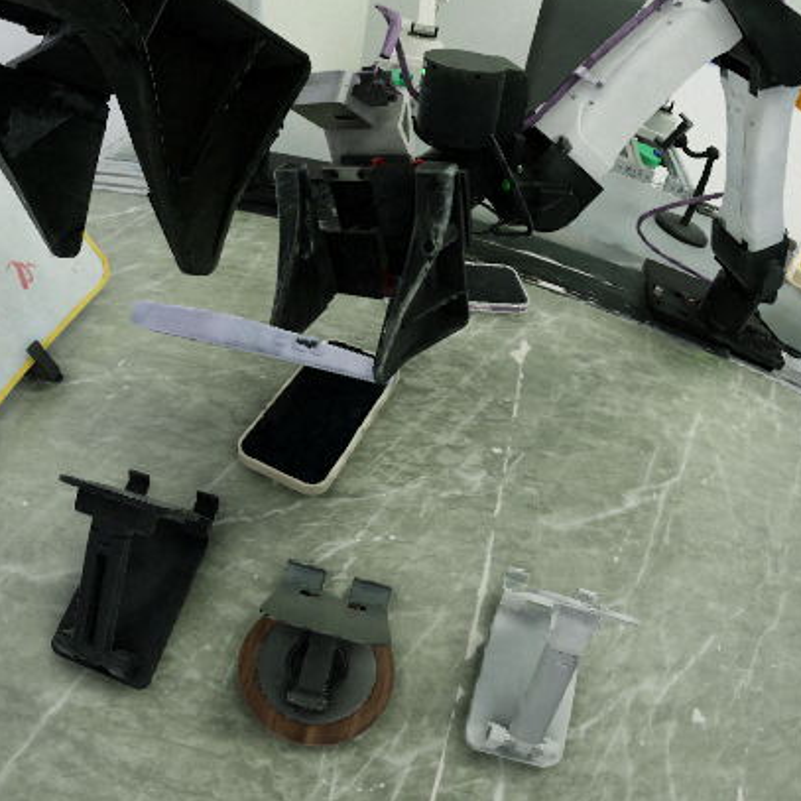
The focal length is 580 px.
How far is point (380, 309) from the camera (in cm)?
54.5
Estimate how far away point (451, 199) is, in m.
0.279
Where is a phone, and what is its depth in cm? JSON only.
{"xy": [311, 351], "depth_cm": 26.4}
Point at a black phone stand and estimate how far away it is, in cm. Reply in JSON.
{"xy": [126, 601], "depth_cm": 34.1}
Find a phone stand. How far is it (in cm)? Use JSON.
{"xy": [323, 674], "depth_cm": 31.5}
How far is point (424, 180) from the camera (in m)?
0.279
